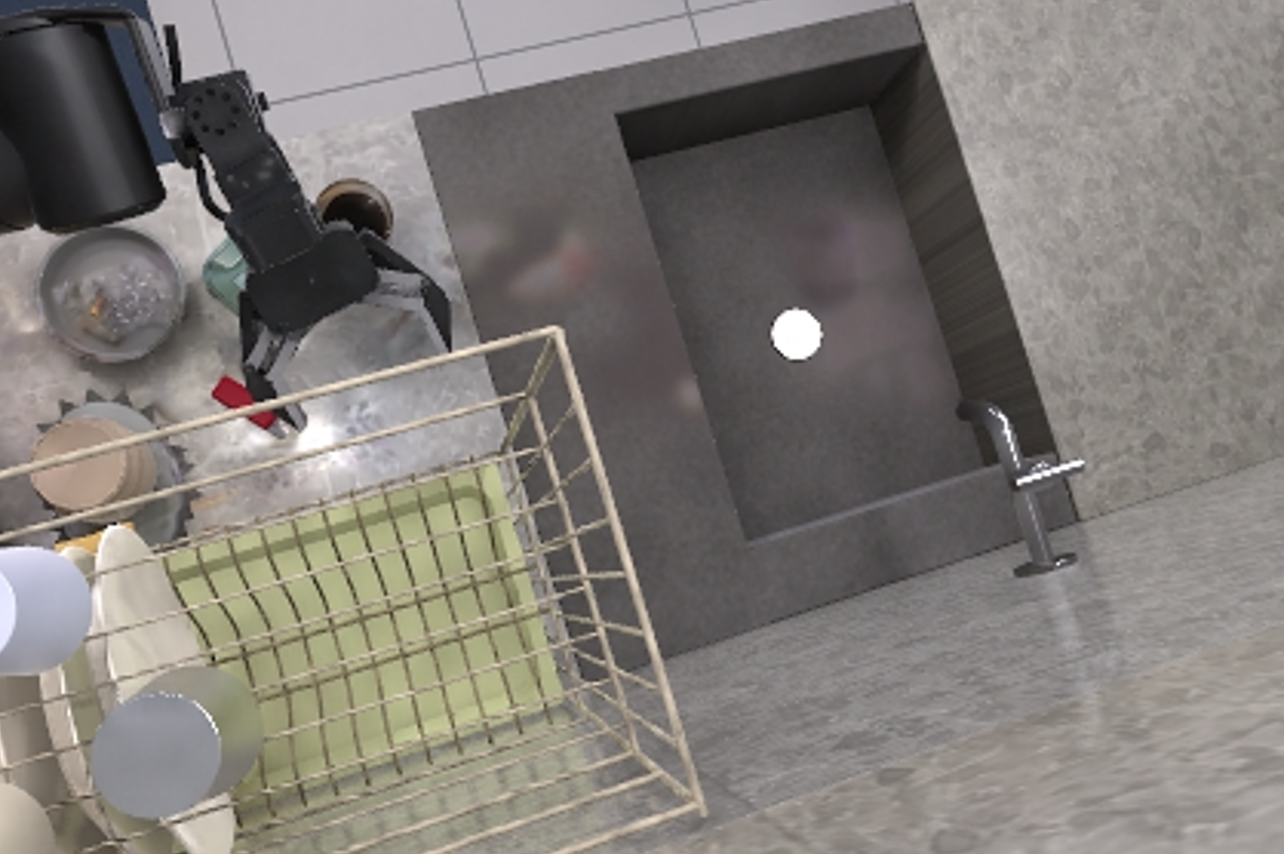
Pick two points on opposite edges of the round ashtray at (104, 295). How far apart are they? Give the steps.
Real size: about 13.0 cm
Opposite edges: (37, 312), (183, 276)
Size in pixels = sqrt((183 - 37)^2 + (312 - 276)^2) = 150 px
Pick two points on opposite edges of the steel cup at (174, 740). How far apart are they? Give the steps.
Real size: about 6.2 cm
Opposite edges: (147, 685), (205, 801)
Size in pixels = sqrt((205 - 147)^2 + (801 - 685)^2) = 130 px
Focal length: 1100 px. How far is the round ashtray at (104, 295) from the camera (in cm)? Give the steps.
Distance from the camera = focal length * real size / size in pixels = 1100 * 13.0 / 150 = 95.3 cm
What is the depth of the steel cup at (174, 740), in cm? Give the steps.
Distance from the camera = focal length * real size / size in pixels = 1100 * 6.2 / 130 = 52.5 cm
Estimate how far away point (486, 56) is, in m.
1.918
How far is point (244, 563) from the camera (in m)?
0.903
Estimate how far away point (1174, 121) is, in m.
1.236
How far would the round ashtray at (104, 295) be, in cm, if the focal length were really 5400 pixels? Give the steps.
Distance from the camera = focal length * real size / size in pixels = 5400 * 13.0 / 150 = 468.0 cm
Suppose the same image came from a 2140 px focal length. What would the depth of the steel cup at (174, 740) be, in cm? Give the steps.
Distance from the camera = focal length * real size / size in pixels = 2140 * 6.2 / 130 = 102.1 cm
